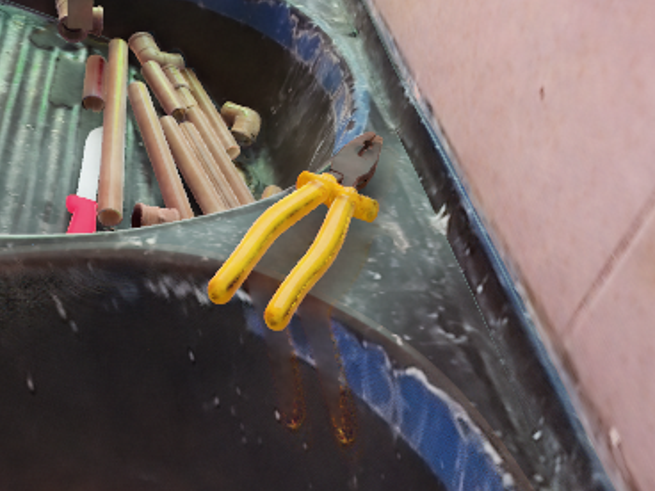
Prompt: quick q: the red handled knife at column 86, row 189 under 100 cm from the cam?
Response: Yes

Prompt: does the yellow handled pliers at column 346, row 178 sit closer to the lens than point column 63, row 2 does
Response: Yes

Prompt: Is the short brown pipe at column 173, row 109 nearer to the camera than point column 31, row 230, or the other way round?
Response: Point column 31, row 230

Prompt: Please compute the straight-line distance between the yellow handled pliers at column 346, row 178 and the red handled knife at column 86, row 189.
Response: 22.8 cm

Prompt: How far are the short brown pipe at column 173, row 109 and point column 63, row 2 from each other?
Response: 13.8 cm

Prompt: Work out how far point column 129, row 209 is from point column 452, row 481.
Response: 35.1 cm

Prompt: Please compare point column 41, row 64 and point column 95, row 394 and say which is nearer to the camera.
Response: Point column 95, row 394

